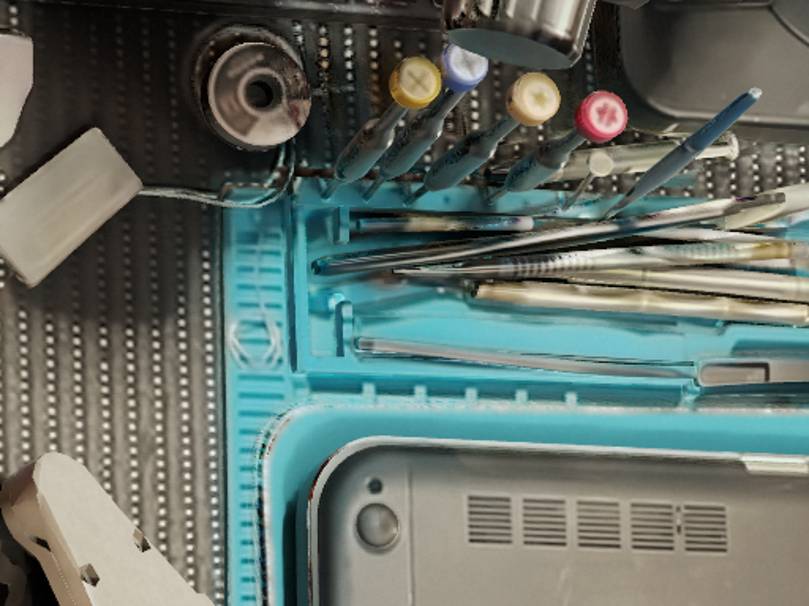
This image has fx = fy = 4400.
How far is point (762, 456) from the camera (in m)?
1.564
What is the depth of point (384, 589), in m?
1.489
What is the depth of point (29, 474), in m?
1.202
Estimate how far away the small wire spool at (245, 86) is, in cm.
152.1
